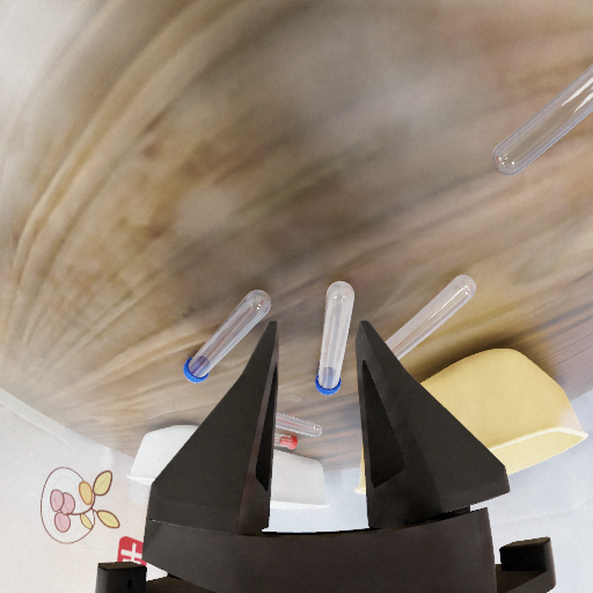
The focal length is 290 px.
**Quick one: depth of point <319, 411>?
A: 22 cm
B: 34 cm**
A

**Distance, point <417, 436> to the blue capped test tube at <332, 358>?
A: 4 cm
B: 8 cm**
B

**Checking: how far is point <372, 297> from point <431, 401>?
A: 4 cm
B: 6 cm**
B

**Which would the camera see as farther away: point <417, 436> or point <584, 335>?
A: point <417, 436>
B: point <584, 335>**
B

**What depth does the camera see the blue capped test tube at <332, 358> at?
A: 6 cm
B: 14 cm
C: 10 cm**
B

